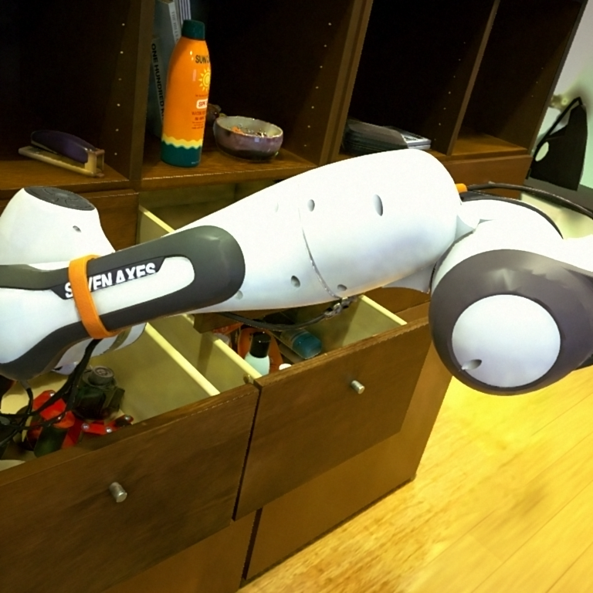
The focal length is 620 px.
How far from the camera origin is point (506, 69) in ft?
4.977

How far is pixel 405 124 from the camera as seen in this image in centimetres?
134.8

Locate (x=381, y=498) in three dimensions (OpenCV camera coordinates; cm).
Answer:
(26.0, 62.1, 191.7)

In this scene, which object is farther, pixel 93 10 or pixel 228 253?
pixel 93 10

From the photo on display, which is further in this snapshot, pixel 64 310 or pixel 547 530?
pixel 547 530

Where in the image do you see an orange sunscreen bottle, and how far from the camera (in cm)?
(188, 115), 85.9 cm

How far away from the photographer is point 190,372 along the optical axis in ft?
2.423

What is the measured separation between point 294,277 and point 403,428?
1.363 metres

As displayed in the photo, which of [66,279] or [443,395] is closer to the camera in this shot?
[66,279]

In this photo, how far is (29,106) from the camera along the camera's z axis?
1.001m

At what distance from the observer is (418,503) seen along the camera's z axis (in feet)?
6.331

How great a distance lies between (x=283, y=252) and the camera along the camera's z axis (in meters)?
0.482

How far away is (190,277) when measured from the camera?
47.6 centimetres

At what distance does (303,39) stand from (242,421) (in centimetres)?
64.3

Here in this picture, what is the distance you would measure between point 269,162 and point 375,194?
1.881 ft

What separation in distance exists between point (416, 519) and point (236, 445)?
1.319 m

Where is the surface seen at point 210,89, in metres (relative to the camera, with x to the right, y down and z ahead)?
(-0.168, -0.404, 1.219)

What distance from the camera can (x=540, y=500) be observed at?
6.714ft
